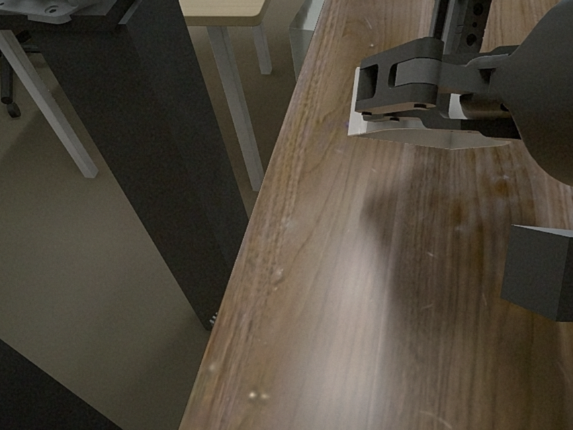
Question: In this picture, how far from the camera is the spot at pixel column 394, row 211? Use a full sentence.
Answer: The estimated depth of the spot at pixel column 394, row 211 from the camera is 37.7 centimeters.

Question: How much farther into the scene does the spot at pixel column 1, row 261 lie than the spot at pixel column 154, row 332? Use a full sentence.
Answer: Subtracting the depth of the spot at pixel column 154, row 332 from that of the spot at pixel column 1, row 261 gives 22.0 centimeters.

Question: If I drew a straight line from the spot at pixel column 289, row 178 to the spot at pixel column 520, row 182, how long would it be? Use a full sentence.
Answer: Taking depth into account, the spot at pixel column 289, row 178 and the spot at pixel column 520, row 182 are 17.7 centimeters apart.

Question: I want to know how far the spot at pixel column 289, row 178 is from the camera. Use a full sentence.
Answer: The spot at pixel column 289, row 178 has a depth from the camera of 41.3 centimeters.

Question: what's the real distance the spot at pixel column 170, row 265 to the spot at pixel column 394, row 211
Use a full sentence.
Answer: As the crow flies, the spot at pixel column 170, row 265 to the spot at pixel column 394, row 211 is 76.8 centimeters.

